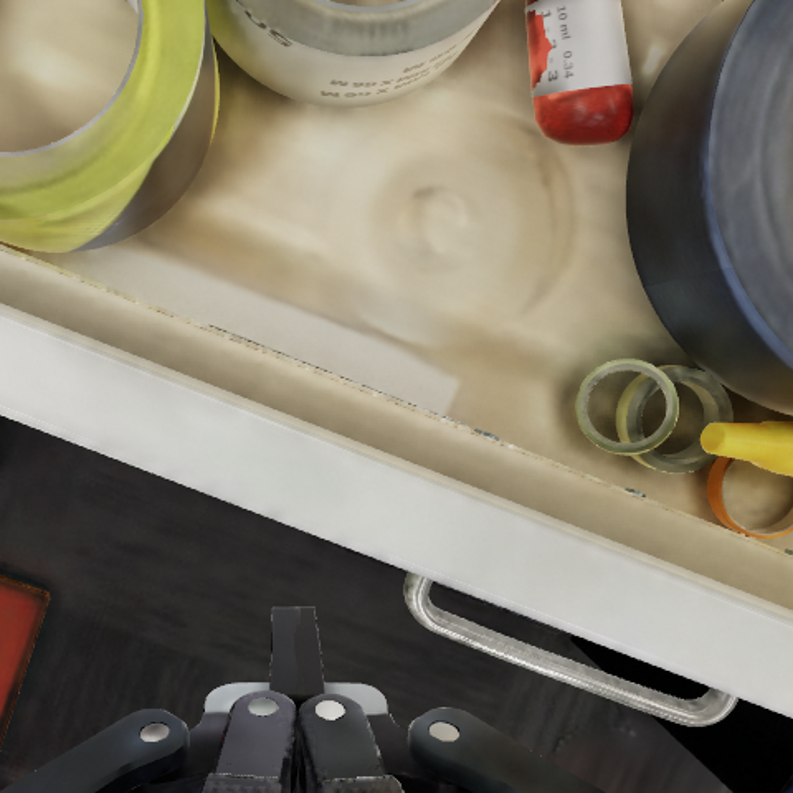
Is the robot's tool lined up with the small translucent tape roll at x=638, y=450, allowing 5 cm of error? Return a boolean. False
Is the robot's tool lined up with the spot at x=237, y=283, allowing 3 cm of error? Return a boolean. False
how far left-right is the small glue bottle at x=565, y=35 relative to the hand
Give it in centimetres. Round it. 8 to the right
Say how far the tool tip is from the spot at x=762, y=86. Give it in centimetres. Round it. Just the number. 19
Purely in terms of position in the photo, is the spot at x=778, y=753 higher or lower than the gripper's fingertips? Lower
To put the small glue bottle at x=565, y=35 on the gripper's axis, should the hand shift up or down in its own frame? up
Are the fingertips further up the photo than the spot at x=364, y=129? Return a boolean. False
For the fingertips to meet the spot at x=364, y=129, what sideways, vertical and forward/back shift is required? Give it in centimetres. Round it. 2 to the right; 13 up; 10 forward
